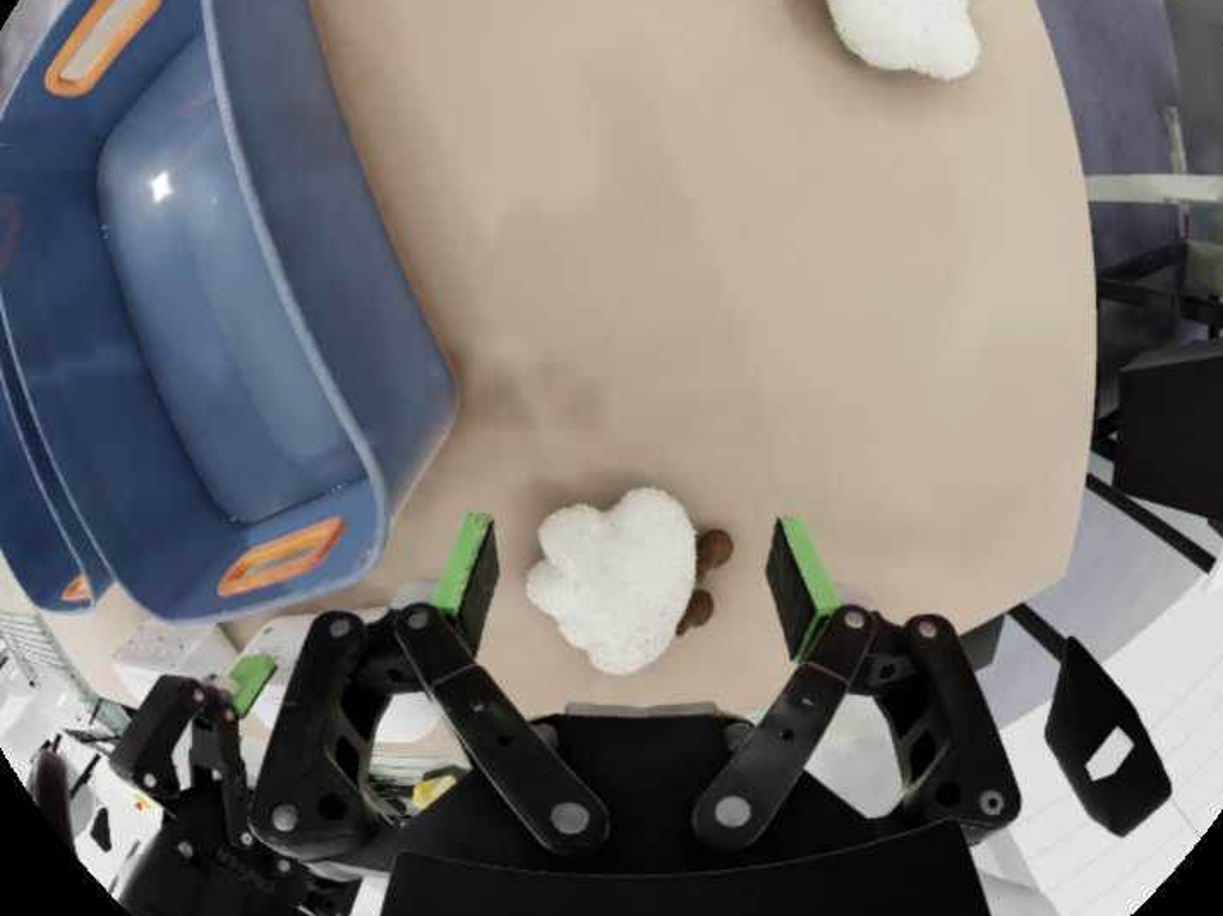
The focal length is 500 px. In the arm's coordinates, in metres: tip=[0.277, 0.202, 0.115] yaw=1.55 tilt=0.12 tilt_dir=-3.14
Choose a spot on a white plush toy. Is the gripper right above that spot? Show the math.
White plush toy: at (604, 580)
Where the gripper would land: (629, 441)
Gap right in the picture ≈ -0.009 m
Gap up in the picture ≈ -0.048 m
Picture right, in the arm's axes = (cos(yaw), sin(yaw)) = (cos(1.55), sin(1.55)) = (0.021, 1.000)
Picture up, in the arm's axes = (-sin(yaw), cos(yaw)) = (-1.000, 0.021)
Move = gap right · picture right + gap up · picture up = -0.009 · (0.021, 1.000) + (-0.048) · (-1.000, 0.021) = (0.048, -0.010) m
New position = tip + move = (0.277, 0.202) + (0.048, -0.010) = (0.325, 0.192) m
Length of the move = √(0.048² + (-0.010)²) = 0.049 m
Lined up (within 0.02 m)? 0.049 ≥ 0.02, so no
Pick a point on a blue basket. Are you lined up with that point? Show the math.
Blue basket: at (144, 301)
Where the gripper would land: (629, 441)
Gap right in the picture ≈ -0.272 m
Gap up in the picture ≈ 0.071 m
Picture right, in the arm's axes = (cos(yaw), sin(yaw)) = (cos(1.55), sin(1.55)) = (0.021, 1.000)
Picture up, in the arm's axes = (-sin(yaw), cos(yaw)) = (-1.000, 0.021)
Move = gap right · picture right + gap up · picture up = -0.272 · (0.021, 1.000) + 0.071 · (-1.000, 0.021) = (-0.077, -0.271) m
New position = tip + move = (0.277, 0.202) + (-0.077, -0.271) = (0.200, -0.069) m
Length of the move = √((-0.077)² + (-0.271)²) = 0.282 m
Lined up (within 0.02 m)? 0.282 ≥ 0.02, so no
